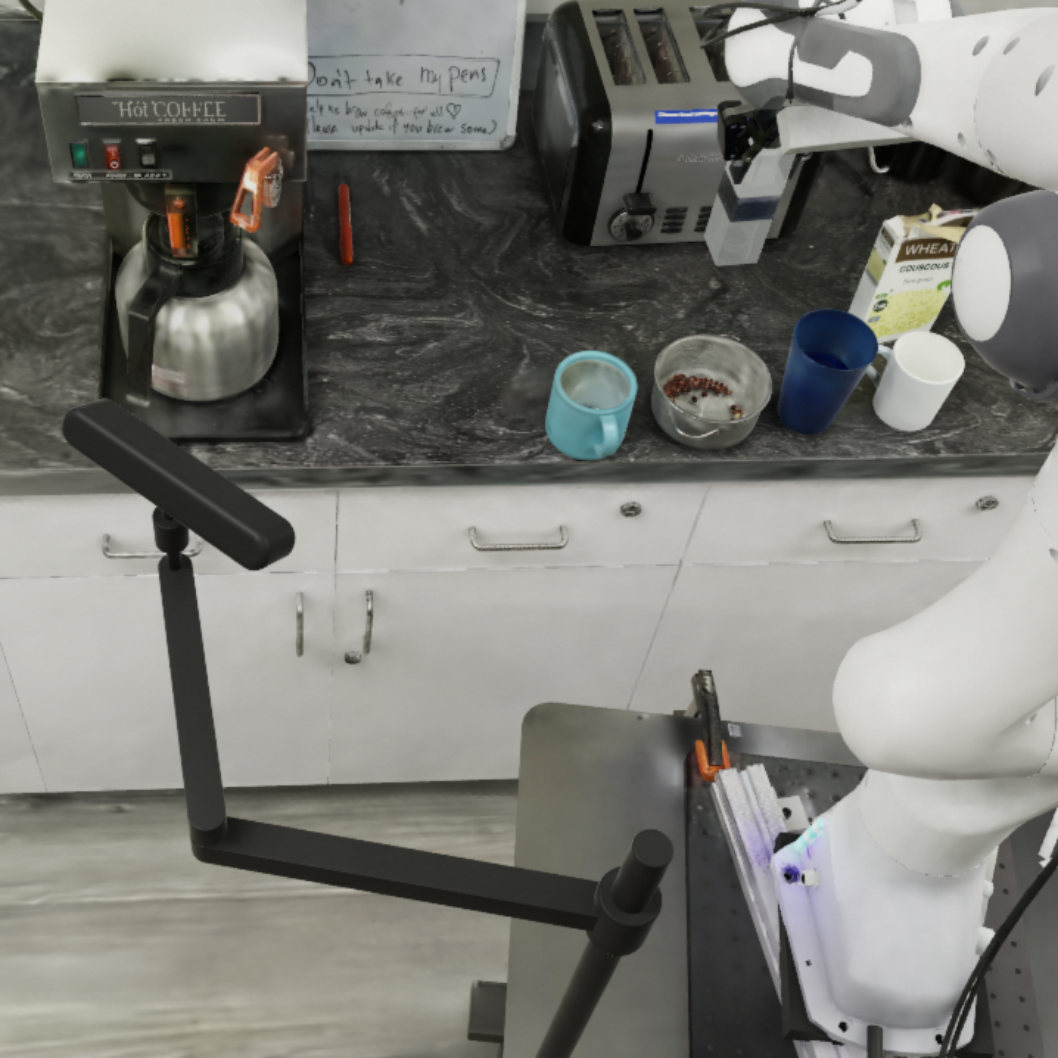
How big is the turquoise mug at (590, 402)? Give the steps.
Physical size: about 11.0 cm
Edges: (576, 458), (603, 352)
Apparent size = sqrt((603 - 576)^2 + (458 - 352)^2) = 109 px
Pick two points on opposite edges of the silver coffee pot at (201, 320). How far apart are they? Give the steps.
Physical size: about 16.0 cm
Edges: (117, 310), (278, 301)
Apparent size = sqrt((278 - 117)^2 + (310 - 301)^2) = 161 px
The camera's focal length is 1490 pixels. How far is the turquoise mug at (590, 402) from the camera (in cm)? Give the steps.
Distance from the camera = focal length * physical size / apparent size = 1490 * 11.0 / 109 = 150.4 cm
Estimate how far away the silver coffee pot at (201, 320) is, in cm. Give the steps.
Distance from the camera = focal length * physical size / apparent size = 1490 * 16.0 / 161 = 148.1 cm
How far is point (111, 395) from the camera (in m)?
1.545
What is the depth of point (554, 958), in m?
1.351
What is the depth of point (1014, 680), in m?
0.964
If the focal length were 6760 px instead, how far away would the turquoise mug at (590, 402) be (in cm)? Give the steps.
Distance from the camera = focal length * physical size / apparent size = 6760 * 11.0 / 109 = 682.2 cm
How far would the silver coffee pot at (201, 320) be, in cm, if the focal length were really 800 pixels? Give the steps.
Distance from the camera = focal length * physical size / apparent size = 800 * 16.0 / 161 = 79.5 cm
